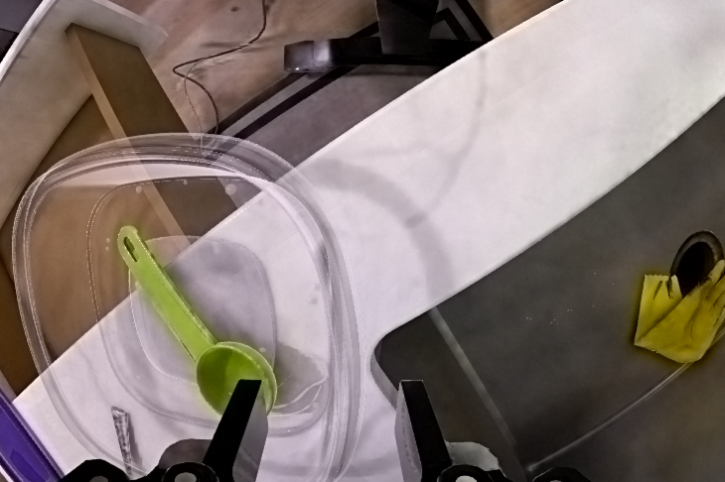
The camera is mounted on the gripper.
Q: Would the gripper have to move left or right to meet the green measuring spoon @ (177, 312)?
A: left
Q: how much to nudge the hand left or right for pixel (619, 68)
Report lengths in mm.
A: 130 mm to the right
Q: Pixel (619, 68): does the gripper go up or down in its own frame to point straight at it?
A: up
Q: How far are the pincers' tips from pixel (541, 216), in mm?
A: 113 mm
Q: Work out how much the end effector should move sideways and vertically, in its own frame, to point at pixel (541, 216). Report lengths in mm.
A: 89 mm to the right and 50 mm up
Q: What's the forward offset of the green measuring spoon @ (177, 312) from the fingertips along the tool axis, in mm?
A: 58 mm
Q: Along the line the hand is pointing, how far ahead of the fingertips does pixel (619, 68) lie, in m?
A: 0.045 m
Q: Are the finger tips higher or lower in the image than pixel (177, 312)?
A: lower
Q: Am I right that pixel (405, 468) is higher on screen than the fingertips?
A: no
